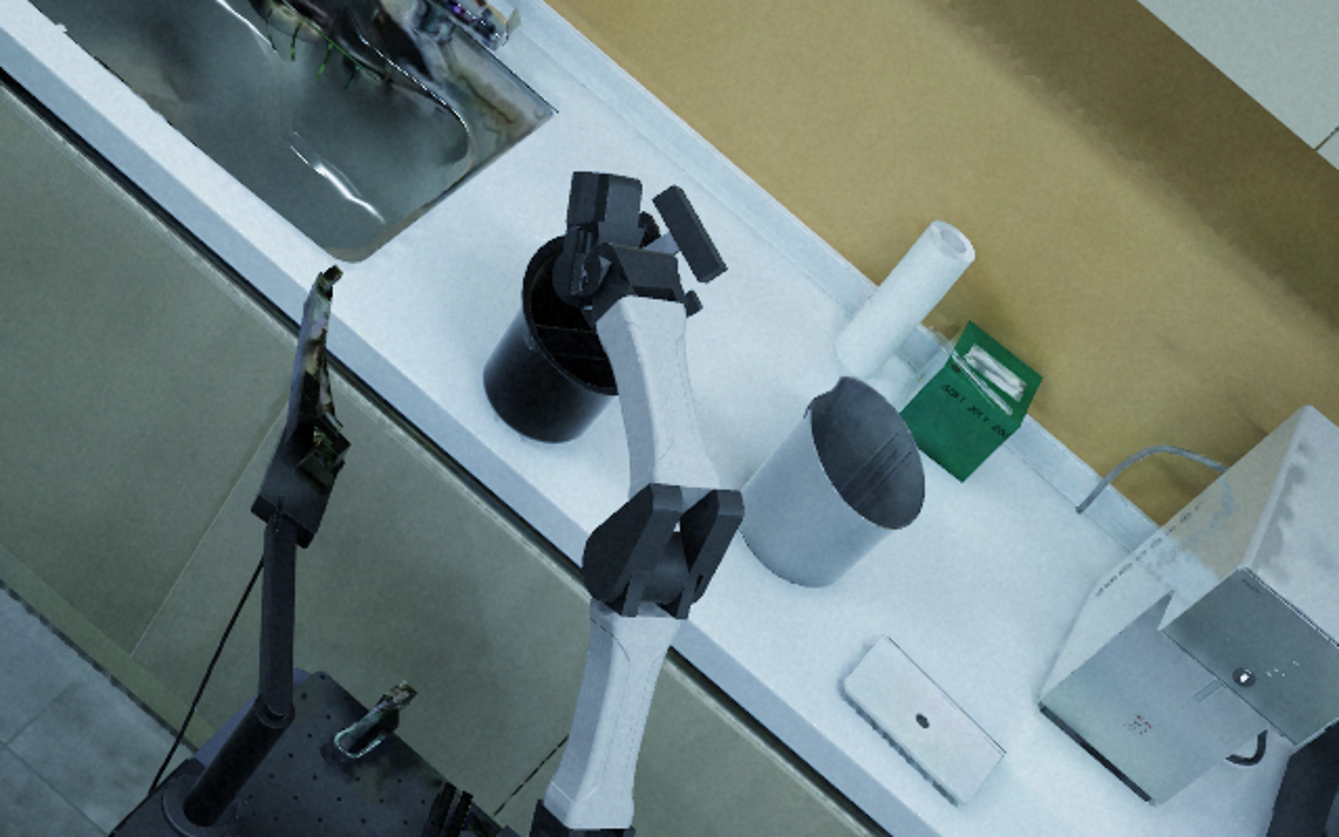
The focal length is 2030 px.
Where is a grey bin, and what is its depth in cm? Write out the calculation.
Position in the image: (800, 505)
Opposite edges: (751, 551), (906, 425)
Span in pixels = sqrt((906 - 751)^2 + (551 - 425)^2) = 200 px
Real span: about 21.7 cm
Depth = focal length * real span / span in pixels = 2030 * 21.7 / 200 = 220.3 cm
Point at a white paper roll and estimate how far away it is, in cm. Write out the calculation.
Position in the image: (860, 350)
Opposite edges: (843, 369), (960, 232)
Span in pixels = sqrt((960 - 843)^2 + (369 - 232)^2) = 180 px
Real span: about 22.3 cm
Depth = focal length * real span / span in pixels = 2030 * 22.3 / 180 = 251.5 cm
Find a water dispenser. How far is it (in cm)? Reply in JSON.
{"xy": [1206, 643], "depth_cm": 199.1}
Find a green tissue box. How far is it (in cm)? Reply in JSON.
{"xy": [952, 417], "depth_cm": 237.7}
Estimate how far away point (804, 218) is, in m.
2.516
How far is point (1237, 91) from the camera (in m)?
2.192
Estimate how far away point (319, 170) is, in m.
2.496
